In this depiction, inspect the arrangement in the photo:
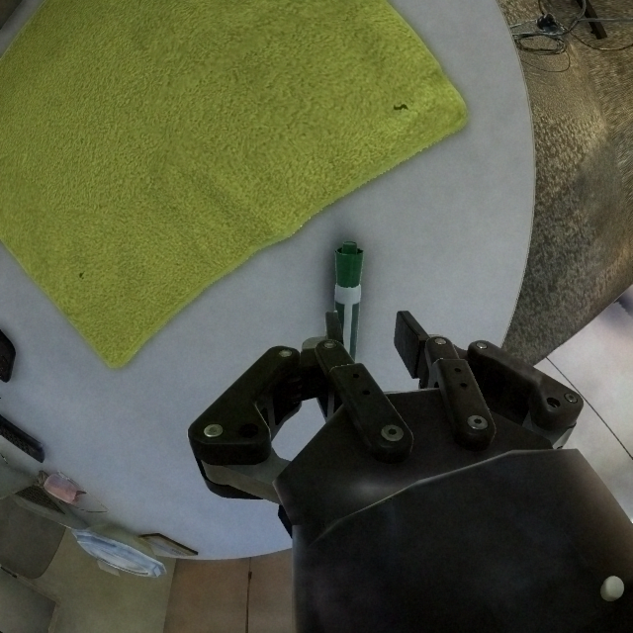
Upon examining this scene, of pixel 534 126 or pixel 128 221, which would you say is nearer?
pixel 128 221

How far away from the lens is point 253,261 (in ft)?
0.69

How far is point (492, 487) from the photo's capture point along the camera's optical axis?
35mm

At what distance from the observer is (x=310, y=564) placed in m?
0.04

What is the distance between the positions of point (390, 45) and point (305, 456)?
22.3 cm

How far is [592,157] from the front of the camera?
2.512ft

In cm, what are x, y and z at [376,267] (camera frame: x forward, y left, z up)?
(21.6, -4.3, 3.5)

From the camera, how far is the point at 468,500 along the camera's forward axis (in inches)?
1.36

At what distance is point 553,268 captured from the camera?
990mm

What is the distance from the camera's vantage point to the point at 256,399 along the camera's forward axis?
3.66 inches

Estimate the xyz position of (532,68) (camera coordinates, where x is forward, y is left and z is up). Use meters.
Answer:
(0.633, -0.749, 0.859)

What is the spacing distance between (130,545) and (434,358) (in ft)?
2.16

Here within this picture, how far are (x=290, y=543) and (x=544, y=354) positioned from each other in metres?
1.38

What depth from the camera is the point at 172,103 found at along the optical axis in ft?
0.50

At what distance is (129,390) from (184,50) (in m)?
0.29

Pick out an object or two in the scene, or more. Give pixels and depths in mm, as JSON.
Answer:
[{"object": "black long remote", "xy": [32, 449], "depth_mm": 300}]
